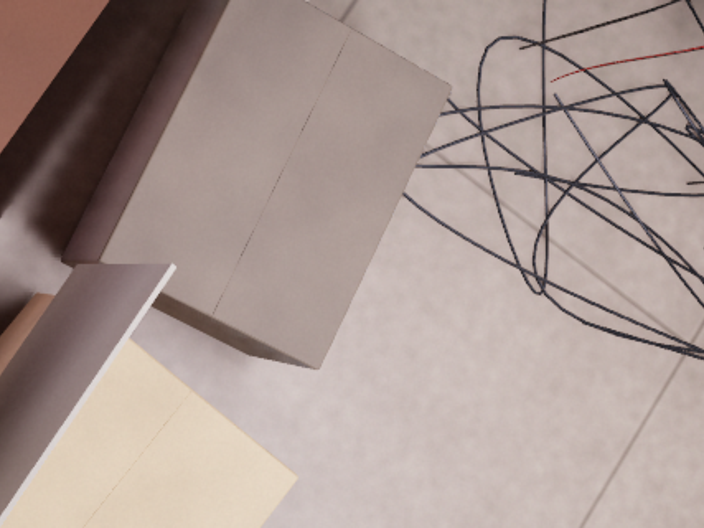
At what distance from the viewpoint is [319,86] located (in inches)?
94.26

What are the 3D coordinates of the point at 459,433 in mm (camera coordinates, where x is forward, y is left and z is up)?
(2920, -201, -317)

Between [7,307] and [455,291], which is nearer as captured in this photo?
[7,307]

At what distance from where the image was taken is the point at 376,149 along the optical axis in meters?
2.423

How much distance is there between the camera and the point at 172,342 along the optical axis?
2.750 m

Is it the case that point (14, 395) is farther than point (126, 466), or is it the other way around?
point (126, 466)

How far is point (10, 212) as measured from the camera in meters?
2.663

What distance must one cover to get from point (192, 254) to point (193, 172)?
12.3 cm

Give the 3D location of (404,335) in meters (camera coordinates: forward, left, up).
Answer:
(2.887, -0.098, -0.133)

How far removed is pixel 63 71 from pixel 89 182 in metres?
0.195

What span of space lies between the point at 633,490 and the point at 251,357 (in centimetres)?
81.6

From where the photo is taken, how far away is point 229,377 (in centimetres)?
278.3

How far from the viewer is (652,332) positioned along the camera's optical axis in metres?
3.048

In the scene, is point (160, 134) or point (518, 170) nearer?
point (160, 134)

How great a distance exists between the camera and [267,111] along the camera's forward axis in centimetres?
236.9

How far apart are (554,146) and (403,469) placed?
68.0 cm

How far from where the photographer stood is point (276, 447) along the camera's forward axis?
2809 mm
